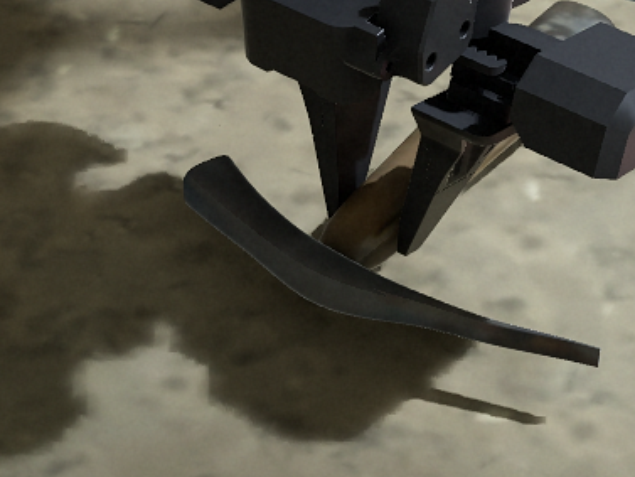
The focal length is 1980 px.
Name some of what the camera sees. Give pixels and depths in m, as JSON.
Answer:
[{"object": "brown wooden handled hammer", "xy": [282, 246], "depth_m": 0.693}]

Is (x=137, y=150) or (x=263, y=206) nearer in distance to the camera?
(x=263, y=206)

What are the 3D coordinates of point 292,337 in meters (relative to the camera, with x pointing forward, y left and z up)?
(0.707, 0.009, -0.036)

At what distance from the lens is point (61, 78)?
82.1 centimetres

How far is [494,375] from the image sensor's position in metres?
0.694

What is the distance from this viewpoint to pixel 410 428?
0.674 m

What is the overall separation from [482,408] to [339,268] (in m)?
0.069

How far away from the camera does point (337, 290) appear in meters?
0.683

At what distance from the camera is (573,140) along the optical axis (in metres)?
0.618

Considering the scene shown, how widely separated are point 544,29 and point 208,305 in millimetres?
180

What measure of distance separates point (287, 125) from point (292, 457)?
179 mm

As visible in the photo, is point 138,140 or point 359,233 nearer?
point 359,233

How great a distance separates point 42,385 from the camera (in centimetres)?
68.9

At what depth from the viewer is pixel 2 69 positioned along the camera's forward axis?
82.5 centimetres

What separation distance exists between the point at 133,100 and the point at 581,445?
9.90 inches

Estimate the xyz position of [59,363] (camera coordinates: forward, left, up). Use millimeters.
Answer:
(697, 91, -44)

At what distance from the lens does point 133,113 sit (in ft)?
2.636

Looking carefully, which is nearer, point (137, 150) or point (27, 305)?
point (27, 305)
